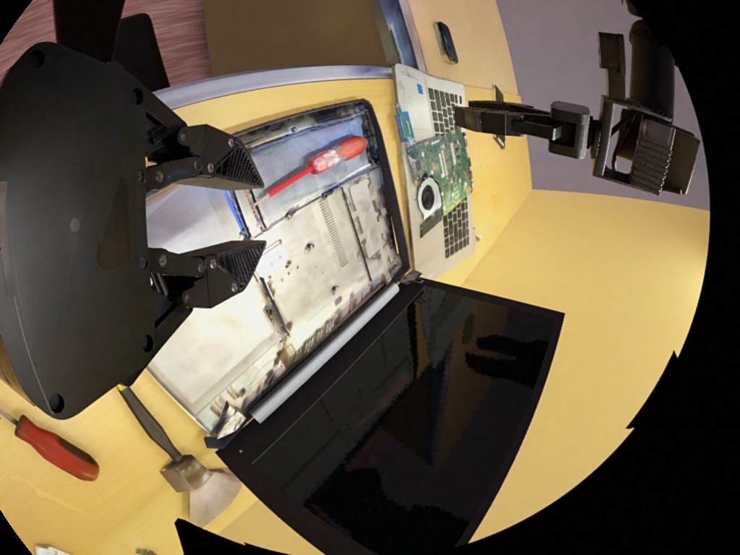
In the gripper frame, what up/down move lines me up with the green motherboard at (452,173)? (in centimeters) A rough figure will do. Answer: 8 centimetres up
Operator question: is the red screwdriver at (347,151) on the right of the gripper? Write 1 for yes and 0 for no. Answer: 1
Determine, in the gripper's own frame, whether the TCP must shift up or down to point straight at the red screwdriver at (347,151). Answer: up
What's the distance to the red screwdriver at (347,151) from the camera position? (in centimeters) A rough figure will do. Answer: 30 centimetres
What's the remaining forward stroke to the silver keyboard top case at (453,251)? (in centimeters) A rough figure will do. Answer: 37 centimetres
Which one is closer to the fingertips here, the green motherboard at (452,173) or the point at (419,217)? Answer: the point at (419,217)
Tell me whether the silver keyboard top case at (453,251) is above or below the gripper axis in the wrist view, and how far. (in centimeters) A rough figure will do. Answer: 7 centimetres down
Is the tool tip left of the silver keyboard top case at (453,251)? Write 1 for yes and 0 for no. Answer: 1
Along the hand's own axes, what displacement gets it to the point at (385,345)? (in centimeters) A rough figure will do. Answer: 9 centimetres to the right, 15 centimetres down, 13 centimetres forward
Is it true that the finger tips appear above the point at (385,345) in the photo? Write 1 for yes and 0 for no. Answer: 1
